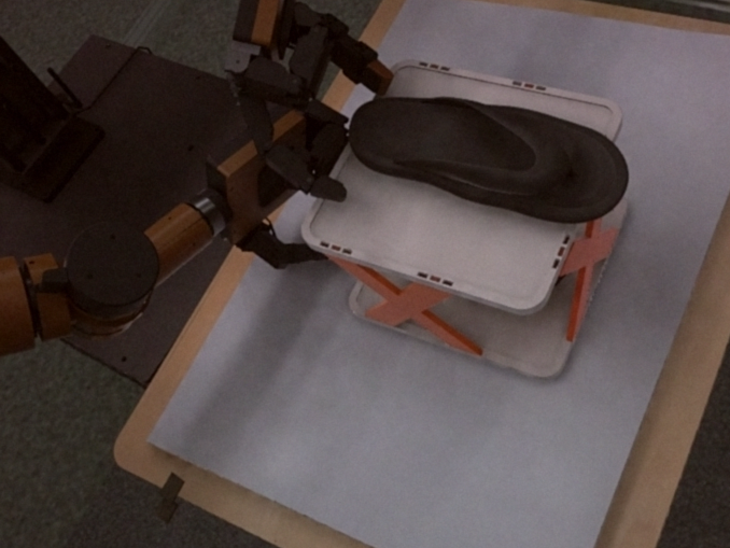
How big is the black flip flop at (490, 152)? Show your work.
Real size ≈ 28.4 cm
Edge pixels: (352, 117), (626, 188)
Size in pixels = √((626 - 352)² + (188 - 117)²) = 283 px
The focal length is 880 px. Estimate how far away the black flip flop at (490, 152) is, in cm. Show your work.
Depth = focal length · real size / size in pixels = 880 · 28.4 / 283 = 88.3 cm
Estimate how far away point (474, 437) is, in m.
0.915
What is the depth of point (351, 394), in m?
0.972
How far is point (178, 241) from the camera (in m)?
0.897
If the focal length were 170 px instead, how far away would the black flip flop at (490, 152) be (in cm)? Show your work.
Depth = focal length · real size / size in pixels = 170 · 28.4 / 283 = 17.1 cm
